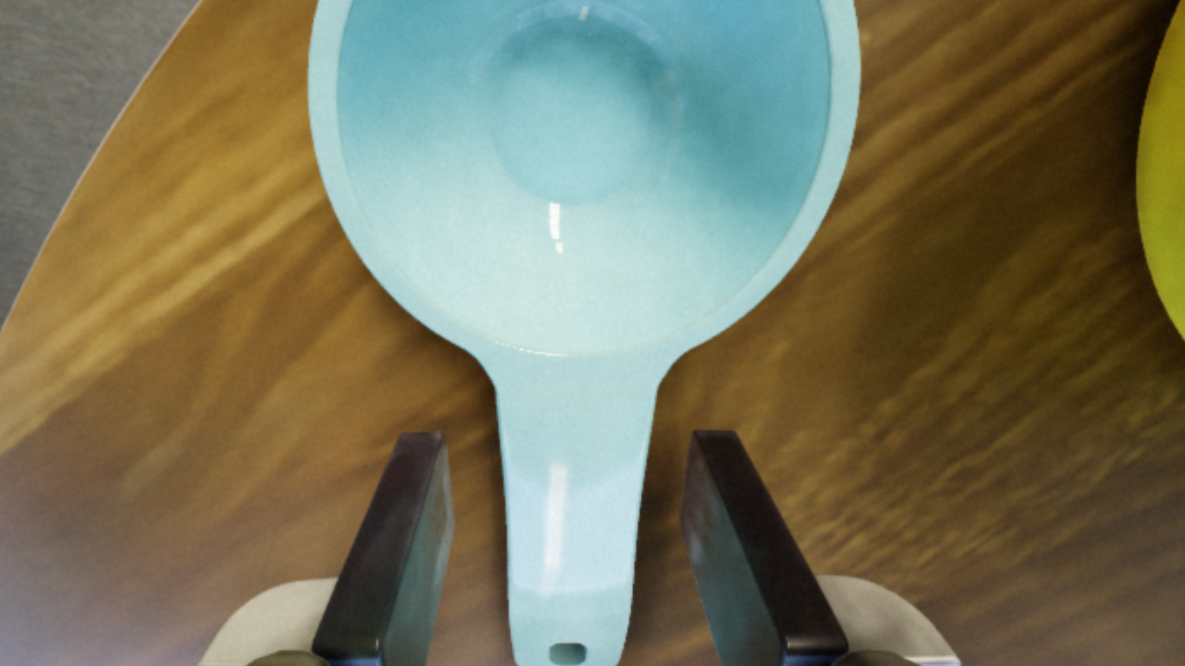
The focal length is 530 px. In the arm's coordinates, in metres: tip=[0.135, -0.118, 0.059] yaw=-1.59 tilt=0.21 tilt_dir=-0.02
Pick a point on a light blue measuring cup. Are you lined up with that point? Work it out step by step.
Light blue measuring cup: pixel (492, 129)
Where the gripper would land: (564, 428)
Gap right in the picture ≈ -0.013 m
Gap up in the picture ≈ 0.057 m
Picture right, in the arm's axes = (cos(yaw), sin(yaw)) = (cos(-1.59), sin(-1.59)) = (-0.019, -1.000)
Picture up, in the arm's axes = (-sin(yaw), cos(yaw)) = (1.000, -0.019)
Move = gap right × picture right + gap up × picture up = -0.013 × (-0.019, -1.000) + 0.057 × (1.000, -0.019) = (0.057, 0.012) m
Goal = tip + move = (0.135, -0.118) + (0.057, 0.012) = (0.192, -0.106) m
Distance to move = √(0.057² + 0.012²) = 0.058 m
Lined up (within 0.02 m)? 0.058 ≥ 0.02, so no
